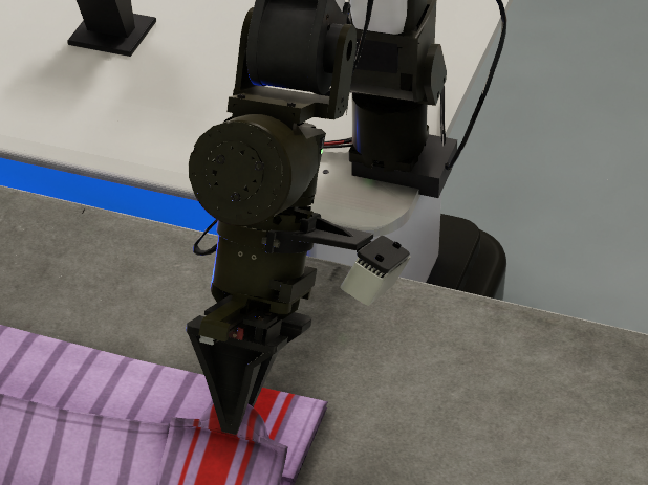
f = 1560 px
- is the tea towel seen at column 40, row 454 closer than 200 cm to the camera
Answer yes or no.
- yes
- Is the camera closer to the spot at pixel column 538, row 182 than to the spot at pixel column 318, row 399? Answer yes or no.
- no
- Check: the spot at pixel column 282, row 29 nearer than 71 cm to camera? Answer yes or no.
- no
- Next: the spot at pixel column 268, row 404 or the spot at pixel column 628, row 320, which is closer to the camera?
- the spot at pixel column 268, row 404
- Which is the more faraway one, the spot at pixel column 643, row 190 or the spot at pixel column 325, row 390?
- the spot at pixel column 643, row 190
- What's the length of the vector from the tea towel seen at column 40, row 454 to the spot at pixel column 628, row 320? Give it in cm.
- 136.0 cm
